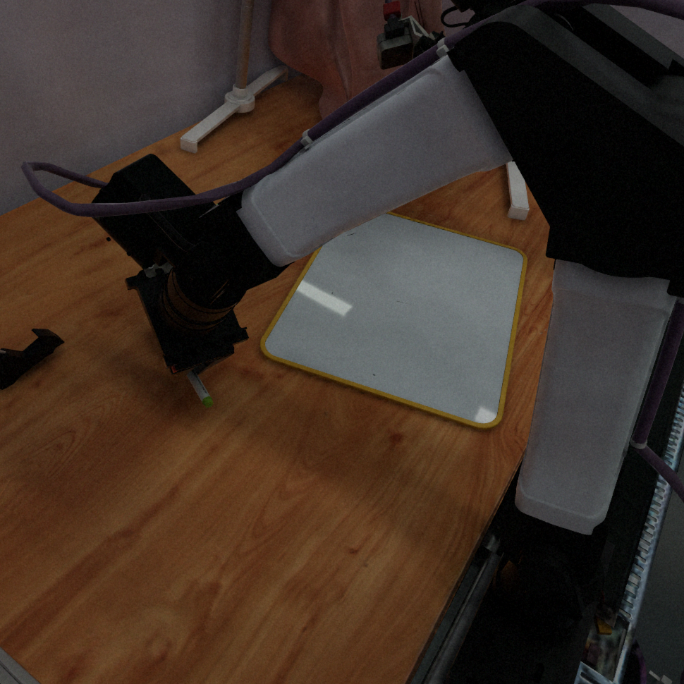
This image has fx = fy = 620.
[request] closest to cam between the whiteboard at pixel x=446, y=312 and the spot at pixel x=110, y=150?
[reply] The whiteboard at pixel x=446, y=312.
[request] closest to cam between the spot at pixel x=529, y=510 and the clothes rack at pixel x=245, y=96?
[reply] The spot at pixel x=529, y=510.
[request] closest to cam between the spot at pixel x=627, y=486 and the spot at pixel x=510, y=350?
[reply] The spot at pixel x=627, y=486.
[request] closest to cam between the spot at pixel x=52, y=249 and the spot at pixel x=318, y=159?
[reply] The spot at pixel x=318, y=159.
[request] Find the depth of the spot at pixel x=397, y=354.
[reply] 71.9 centimeters.
[request] The whiteboard at pixel x=446, y=312 from the clothes rack at pixel x=245, y=96, distance?
[reply] 58.4 centimeters.
